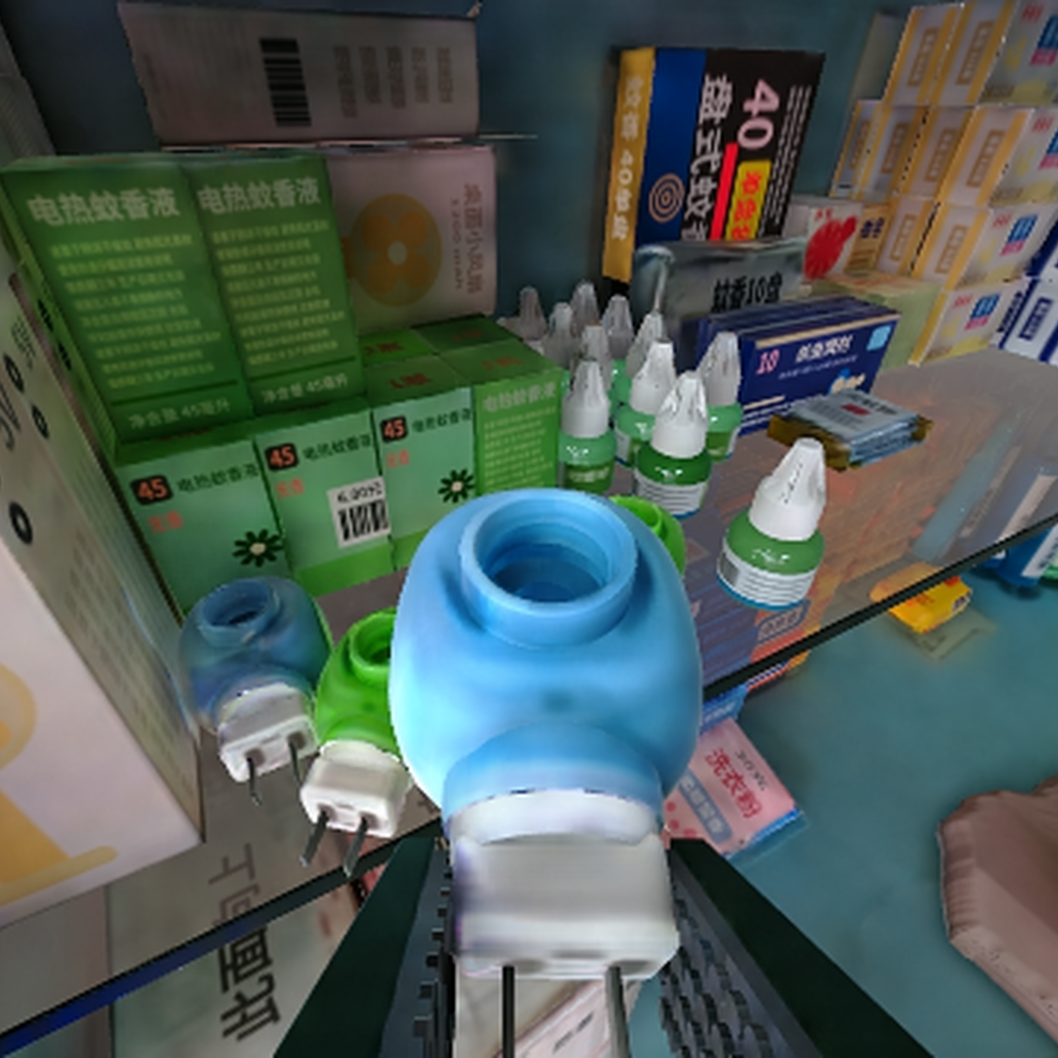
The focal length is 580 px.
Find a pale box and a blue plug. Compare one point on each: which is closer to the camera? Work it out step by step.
Pale box: at (186, 66), depth ≈ 23.4 cm
Blue plug: at (562, 868), depth ≈ 7.0 cm
Compare the depths: 7.0 < 23.4
Closer: blue plug
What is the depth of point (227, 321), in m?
0.20
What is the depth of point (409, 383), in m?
0.25
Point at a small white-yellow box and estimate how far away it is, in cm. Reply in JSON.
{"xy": [921, 24], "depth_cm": 42.5}
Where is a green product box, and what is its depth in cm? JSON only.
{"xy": [148, 289], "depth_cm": 18.6}
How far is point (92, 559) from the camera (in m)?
0.15
